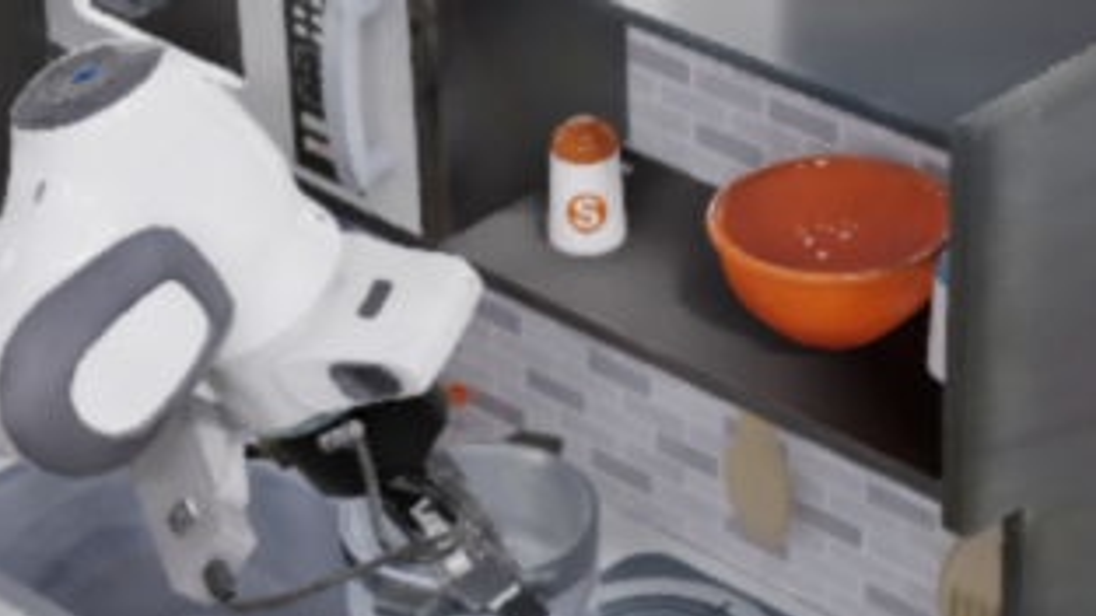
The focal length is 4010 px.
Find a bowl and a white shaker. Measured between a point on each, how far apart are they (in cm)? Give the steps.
Bowl: pixel (800, 239), depth ~ 176.0 cm
White shaker: pixel (590, 225), depth ~ 179.1 cm
Offset in the image plane ~ 9.0 cm
Depth offset = 179.1 - 176.0 = 3.1 cm
Distance = sqrt(offset in the image plane**2 + depth offset**2) = sqrt(9.0**2 + 3.1**2) = 9.5 cm
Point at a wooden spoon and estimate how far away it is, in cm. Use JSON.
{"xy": [761, 519], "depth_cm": 191.2}
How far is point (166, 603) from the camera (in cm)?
208.5
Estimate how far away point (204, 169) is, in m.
1.636
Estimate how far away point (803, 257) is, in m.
1.760
